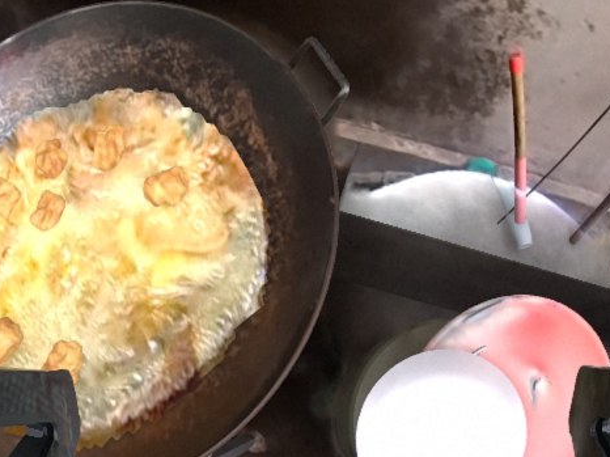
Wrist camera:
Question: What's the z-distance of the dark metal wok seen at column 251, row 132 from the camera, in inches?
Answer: Somewhere near 22.2 in.

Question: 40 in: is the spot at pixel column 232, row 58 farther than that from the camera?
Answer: no

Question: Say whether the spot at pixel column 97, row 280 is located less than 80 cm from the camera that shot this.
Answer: yes

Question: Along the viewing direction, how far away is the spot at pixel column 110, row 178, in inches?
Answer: Roughly 22.6 in.

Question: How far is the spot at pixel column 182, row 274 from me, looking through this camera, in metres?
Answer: Approximately 0.529 m.

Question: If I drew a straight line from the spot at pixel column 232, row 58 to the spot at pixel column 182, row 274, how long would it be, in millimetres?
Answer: The distance is about 295 mm.

